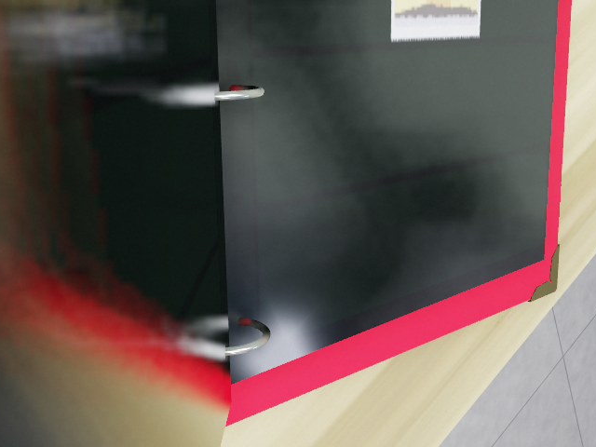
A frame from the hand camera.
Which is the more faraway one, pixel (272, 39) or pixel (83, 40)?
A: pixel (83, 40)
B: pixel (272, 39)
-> B
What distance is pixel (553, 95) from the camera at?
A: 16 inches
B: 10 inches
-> A
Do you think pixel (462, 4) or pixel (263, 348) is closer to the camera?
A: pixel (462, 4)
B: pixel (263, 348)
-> B
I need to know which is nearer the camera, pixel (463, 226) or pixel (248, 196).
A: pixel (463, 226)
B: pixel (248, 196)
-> B
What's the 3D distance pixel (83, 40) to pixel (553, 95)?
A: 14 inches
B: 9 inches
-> A
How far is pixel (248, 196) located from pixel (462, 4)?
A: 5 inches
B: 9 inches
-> A
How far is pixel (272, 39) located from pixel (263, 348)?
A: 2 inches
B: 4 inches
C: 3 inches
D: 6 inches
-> B
